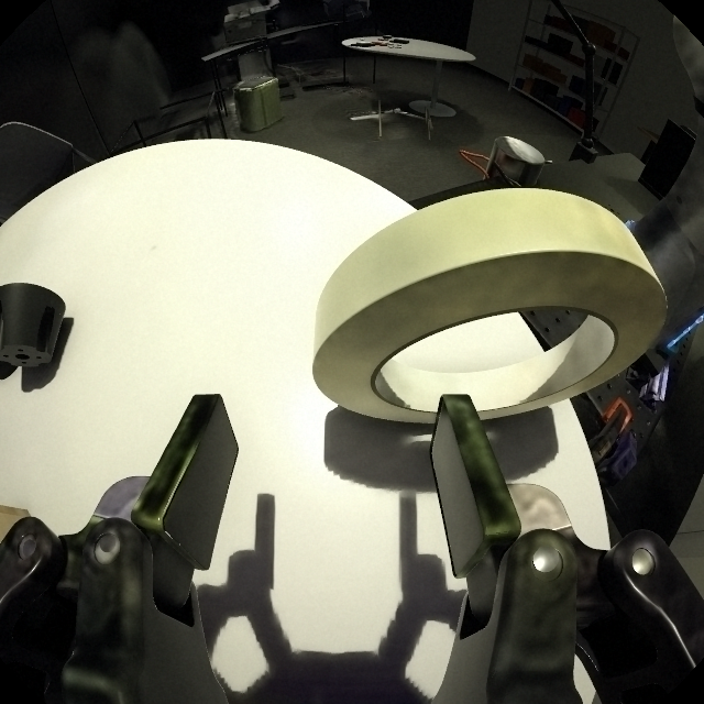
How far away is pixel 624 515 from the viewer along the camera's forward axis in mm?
231

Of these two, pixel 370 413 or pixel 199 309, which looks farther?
pixel 199 309

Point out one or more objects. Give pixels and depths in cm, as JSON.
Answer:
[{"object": "cream tape roll", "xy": [481, 255], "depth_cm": 4.7}]

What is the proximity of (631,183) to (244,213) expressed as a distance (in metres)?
1.017

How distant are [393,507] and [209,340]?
0.125 metres

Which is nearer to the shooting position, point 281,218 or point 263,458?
point 263,458

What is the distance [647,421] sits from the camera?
269 millimetres

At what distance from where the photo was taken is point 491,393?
0.419 ft

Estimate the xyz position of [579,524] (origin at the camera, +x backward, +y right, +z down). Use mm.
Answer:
(-116, 114, 86)

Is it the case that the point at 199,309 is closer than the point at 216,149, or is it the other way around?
the point at 199,309

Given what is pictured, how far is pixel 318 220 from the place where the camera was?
0.670 feet

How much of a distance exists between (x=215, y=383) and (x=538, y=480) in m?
0.167

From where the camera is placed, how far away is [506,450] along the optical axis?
13.6 centimetres

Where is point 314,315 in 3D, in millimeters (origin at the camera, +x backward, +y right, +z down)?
(-169, -20, -20)

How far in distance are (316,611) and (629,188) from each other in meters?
1.036

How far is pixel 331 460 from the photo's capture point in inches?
5.32

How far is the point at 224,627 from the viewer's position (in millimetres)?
97

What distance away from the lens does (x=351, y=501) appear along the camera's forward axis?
12.7 cm
